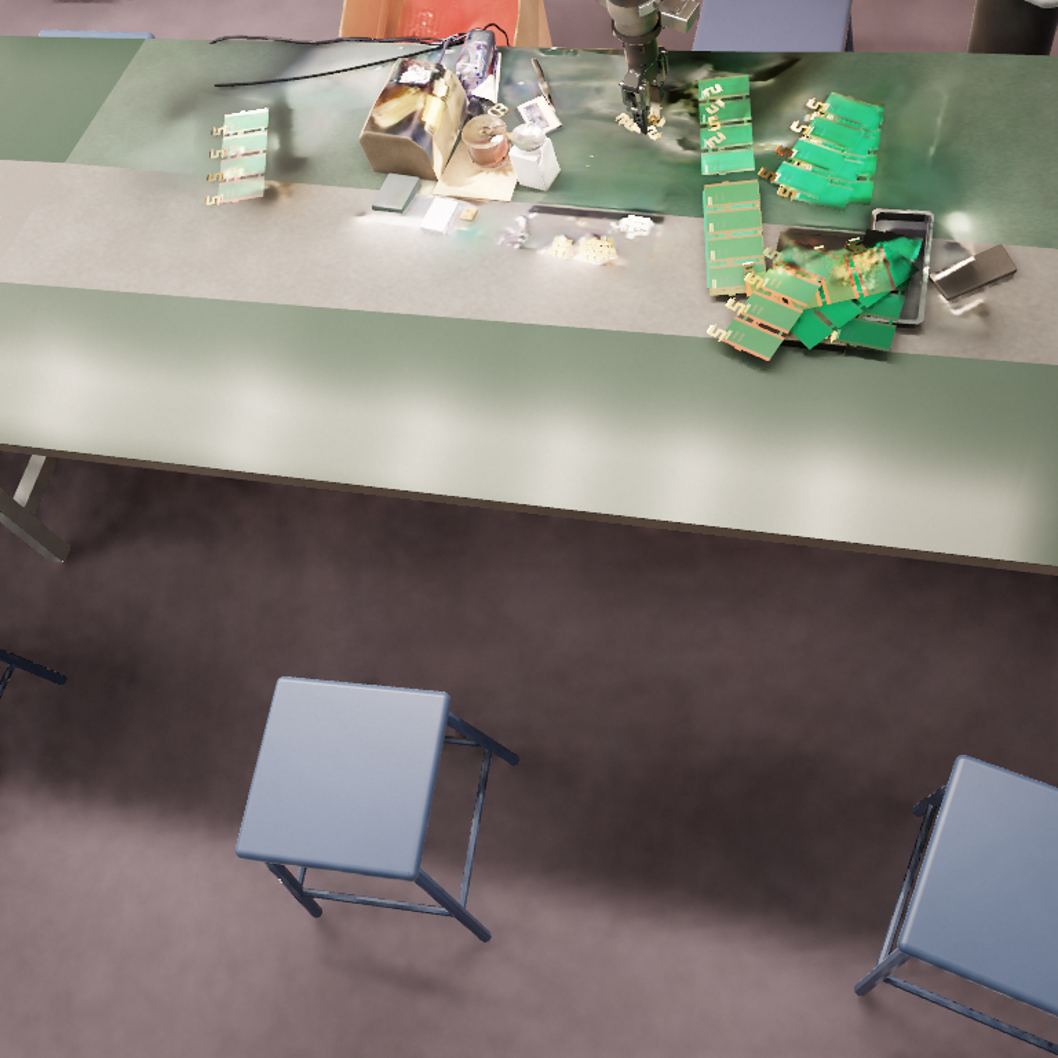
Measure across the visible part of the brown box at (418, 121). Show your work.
Actual size: about 14.7 cm
Endpoints: (374, 103), (457, 138)
Size in the image = sqrt((457 - 374)^2 + (138 - 103)^2) = 90 px
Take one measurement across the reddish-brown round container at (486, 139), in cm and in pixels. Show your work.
Actual size: about 8.8 cm
Endpoints: (478, 115), (496, 166)
Size in the image = sqrt((496 - 478)^2 + (166 - 115)^2) = 54 px
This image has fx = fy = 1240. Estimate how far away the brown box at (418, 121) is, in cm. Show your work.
Distance from the camera = focal length * actual size / size in the image = 1240 * 14.7 / 90 = 202.5 cm
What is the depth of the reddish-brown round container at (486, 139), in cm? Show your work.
Distance from the camera = focal length * actual size / size in the image = 1240 * 8.8 / 54 = 202.1 cm
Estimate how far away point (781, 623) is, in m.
2.348
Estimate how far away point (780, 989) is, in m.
2.070
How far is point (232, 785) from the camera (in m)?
2.400
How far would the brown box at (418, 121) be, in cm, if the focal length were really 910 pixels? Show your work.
Distance from the camera = focal length * actual size / size in the image = 910 * 14.7 / 90 = 148.6 cm
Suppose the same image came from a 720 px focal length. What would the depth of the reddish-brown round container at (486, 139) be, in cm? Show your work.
Distance from the camera = focal length * actual size / size in the image = 720 * 8.8 / 54 = 117.3 cm
